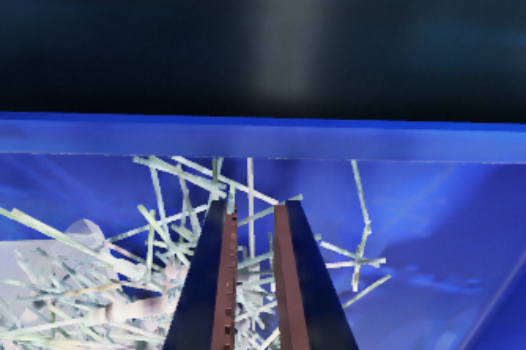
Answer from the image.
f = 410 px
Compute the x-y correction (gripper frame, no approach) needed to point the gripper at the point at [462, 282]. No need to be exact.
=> right 8 cm; down 4 cm
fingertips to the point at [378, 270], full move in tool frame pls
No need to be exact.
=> right 5 cm; down 4 cm; forward 3 cm
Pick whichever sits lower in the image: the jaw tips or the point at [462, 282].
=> the point at [462, 282]
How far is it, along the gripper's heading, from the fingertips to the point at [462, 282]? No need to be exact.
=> 3 cm
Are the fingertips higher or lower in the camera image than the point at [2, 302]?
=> higher
